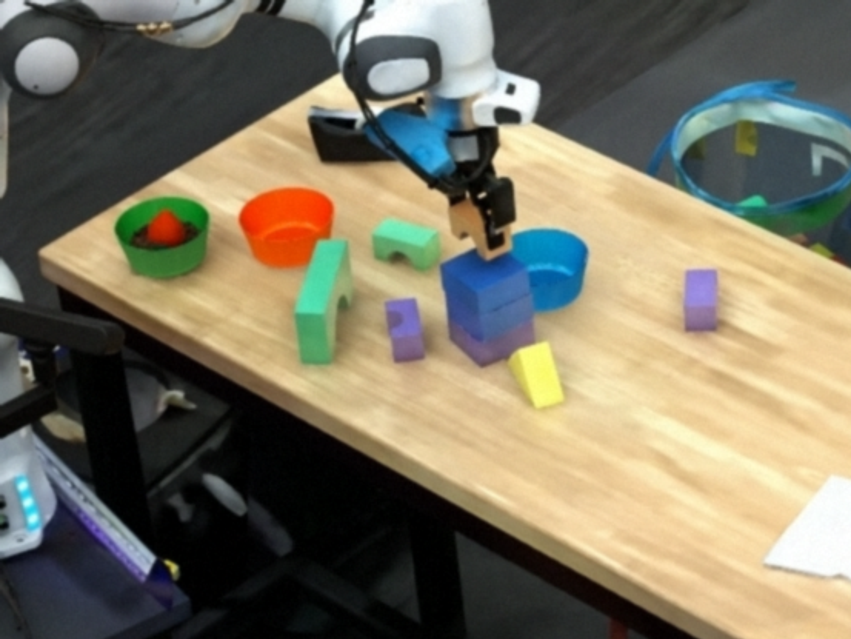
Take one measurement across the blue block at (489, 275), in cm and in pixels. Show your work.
Physical size ≈ 9.0 cm
Edge pixels: (450, 295), (518, 261)
Size in pixels = √((518 - 450)² + (295 - 261)²) = 76 px
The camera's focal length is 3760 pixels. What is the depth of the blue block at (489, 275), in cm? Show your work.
Depth = focal length × physical size / size in pixels = 3760 × 9.0 / 76 = 445.3 cm
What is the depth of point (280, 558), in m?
5.253
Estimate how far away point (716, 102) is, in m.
4.980
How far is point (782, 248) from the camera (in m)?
4.587
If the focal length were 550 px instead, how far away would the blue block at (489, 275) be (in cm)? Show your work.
Depth = focal length × physical size / size in pixels = 550 × 9.0 / 76 = 65.1 cm
